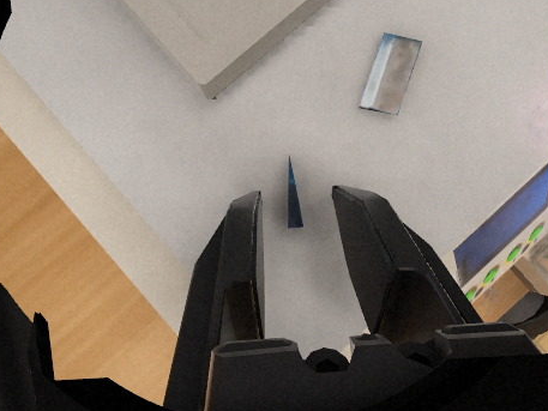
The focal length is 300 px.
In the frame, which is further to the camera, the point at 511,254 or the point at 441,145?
the point at 511,254

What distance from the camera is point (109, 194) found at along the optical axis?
14.5 centimetres

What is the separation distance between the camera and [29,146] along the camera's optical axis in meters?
0.147

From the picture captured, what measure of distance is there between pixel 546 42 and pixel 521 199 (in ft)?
0.259

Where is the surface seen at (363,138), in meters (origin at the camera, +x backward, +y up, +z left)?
(-0.137, 0.031, -0.042)

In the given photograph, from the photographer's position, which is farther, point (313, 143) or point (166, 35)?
point (313, 143)

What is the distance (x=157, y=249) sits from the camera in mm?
143

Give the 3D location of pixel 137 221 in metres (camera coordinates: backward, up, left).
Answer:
(-0.145, -0.008, 0.067)

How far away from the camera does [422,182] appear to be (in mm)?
136

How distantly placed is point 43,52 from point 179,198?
93mm

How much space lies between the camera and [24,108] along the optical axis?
14.9 cm

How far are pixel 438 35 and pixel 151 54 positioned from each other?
0.135 m

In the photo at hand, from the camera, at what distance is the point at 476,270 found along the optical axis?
0.612 ft

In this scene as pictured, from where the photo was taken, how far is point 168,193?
5.25 inches

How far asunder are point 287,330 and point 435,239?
79 mm

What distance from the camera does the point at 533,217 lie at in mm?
190

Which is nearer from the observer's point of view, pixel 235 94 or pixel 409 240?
pixel 409 240
